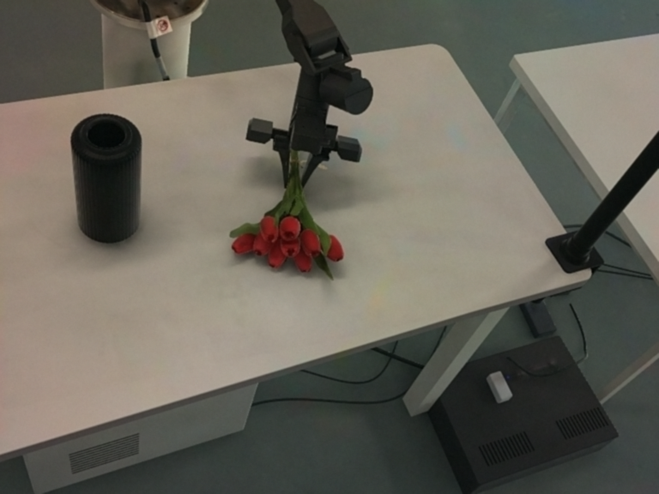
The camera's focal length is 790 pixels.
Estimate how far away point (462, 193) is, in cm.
140.8
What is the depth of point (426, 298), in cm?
126.4
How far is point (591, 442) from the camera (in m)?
1.922
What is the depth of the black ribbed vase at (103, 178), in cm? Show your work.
Real size ≈ 9.2 cm
Edge pixels: (73, 178), (141, 178)
Size in the image = 141 − 73 = 68 px
Depth = focal length × real size / size in the image = 790 × 9.2 / 68 = 106.9 cm
